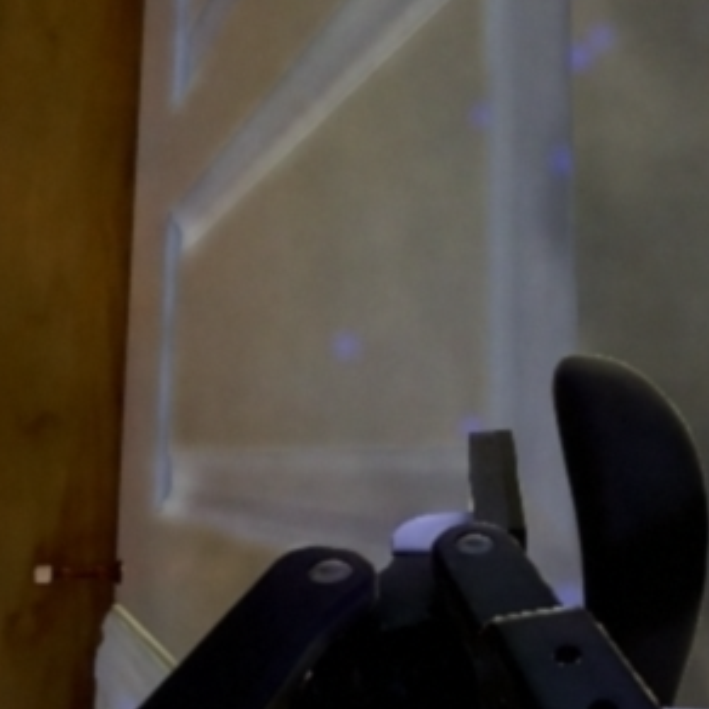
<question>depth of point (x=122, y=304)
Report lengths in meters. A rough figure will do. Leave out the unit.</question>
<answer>1.03</answer>
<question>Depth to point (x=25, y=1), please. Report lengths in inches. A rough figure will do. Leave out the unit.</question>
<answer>40</answer>
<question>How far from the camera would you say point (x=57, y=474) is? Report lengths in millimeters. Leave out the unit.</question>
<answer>992</answer>
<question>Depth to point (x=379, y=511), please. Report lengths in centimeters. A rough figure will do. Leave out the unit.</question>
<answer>38</answer>
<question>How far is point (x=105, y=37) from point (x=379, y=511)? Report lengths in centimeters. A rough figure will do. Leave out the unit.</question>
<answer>84</answer>
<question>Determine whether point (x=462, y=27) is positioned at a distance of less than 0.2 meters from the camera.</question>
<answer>No.</answer>
